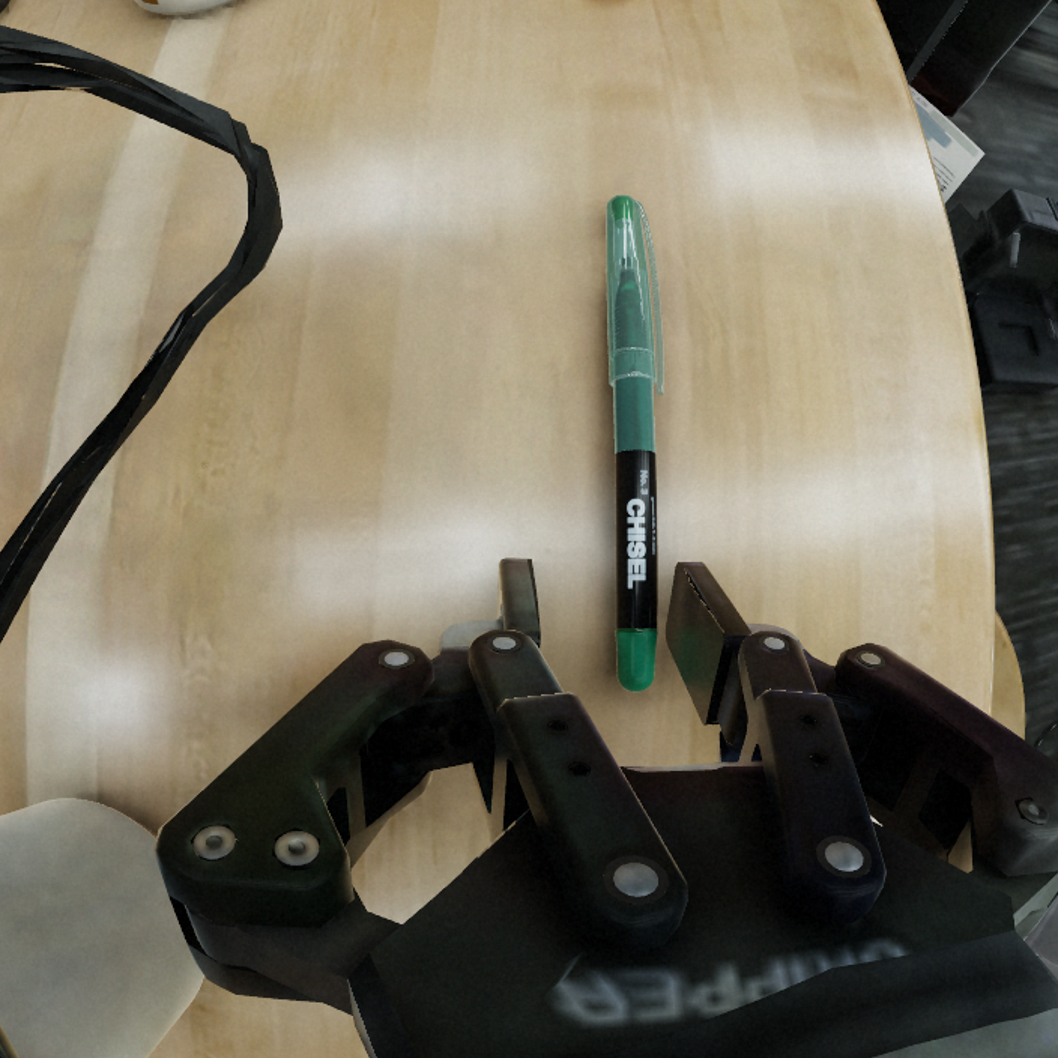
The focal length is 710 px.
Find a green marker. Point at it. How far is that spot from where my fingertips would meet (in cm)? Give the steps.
Where the fingertips would meet: at (598, 593), depth ≈ 16.8 cm
Green marker: at (631, 567), depth ≈ 16.7 cm
Forward = object depth - fingertip depth = 16.7 - 16.8 = -0.1 cm
Right of the fingertips ≈ 0.8 cm
Down from the fingertips ≈ -0.6 cm
Distance = √(forward² + right² + down²) = √((-0.1)² + 0.8² + (-0.6)²) = 1.0 cm
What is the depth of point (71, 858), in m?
0.127
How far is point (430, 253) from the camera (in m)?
0.190
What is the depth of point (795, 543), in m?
0.177
